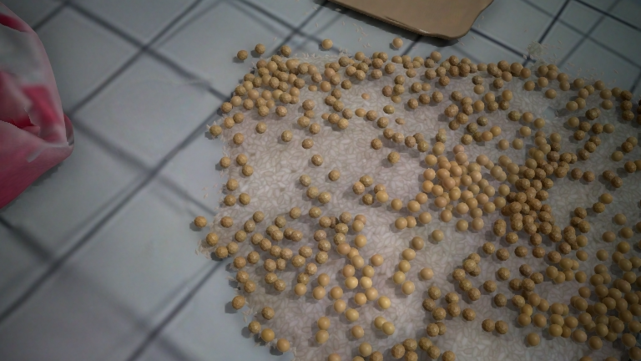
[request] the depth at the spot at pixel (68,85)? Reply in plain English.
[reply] In this image, the depth of the spot at pixel (68,85) is roughly 400mm.
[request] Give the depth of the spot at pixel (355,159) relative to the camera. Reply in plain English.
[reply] Looking through the camera, the spot at pixel (355,159) is about 371mm away.
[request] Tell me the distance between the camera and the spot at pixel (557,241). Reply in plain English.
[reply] The photo places the spot at pixel (557,241) at a depth of 355mm.
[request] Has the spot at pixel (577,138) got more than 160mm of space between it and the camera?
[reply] Yes.
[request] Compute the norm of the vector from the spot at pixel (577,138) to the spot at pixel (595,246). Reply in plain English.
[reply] distance from the spot at pixel (577,138) to the spot at pixel (595,246) is roughly 61mm
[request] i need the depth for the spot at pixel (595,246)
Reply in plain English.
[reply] The spot at pixel (595,246) has a depth from the camera of 365mm.
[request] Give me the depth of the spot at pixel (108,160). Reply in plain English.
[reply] From the viewpoint of this photo, the spot at pixel (108,160) is 378mm away.
